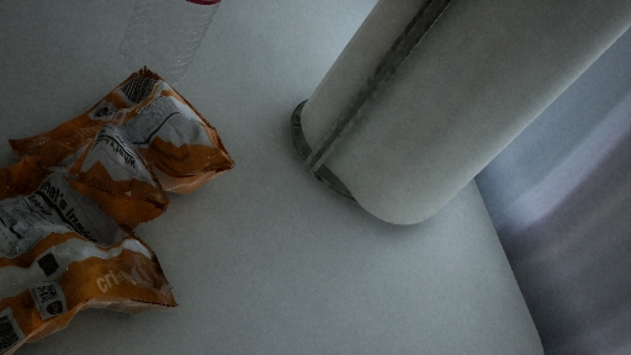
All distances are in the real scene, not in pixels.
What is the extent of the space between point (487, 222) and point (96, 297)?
0.441 metres

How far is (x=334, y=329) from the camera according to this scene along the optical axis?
1.772ft

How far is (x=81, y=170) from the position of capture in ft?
1.538

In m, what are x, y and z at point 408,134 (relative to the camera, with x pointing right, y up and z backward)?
(0.076, 0.035, -0.565)

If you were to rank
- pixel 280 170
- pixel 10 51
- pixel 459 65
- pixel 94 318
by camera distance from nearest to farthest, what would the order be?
1. pixel 94 318
2. pixel 459 65
3. pixel 10 51
4. pixel 280 170

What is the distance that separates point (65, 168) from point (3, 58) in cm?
13.5

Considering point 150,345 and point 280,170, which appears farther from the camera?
point 280,170

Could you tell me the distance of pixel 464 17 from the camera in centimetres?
50.4

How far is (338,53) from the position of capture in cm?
78.6

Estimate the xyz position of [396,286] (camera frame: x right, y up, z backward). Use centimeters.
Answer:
(7.0, -9.5, -60.2)

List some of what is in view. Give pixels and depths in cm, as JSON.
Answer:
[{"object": "paper towel holder", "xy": [360, 91], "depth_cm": 56.5}, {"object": "orange snack bag", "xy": [128, 139], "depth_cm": 47.9}]

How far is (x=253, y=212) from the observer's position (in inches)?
22.62

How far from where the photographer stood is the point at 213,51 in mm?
680

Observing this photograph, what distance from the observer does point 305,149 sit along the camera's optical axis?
0.655m

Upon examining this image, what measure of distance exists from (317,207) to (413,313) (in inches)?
4.87

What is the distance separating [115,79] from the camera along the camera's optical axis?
1.943ft

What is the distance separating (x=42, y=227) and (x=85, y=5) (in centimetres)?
28.0

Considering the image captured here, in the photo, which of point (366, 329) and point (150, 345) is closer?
point (150, 345)
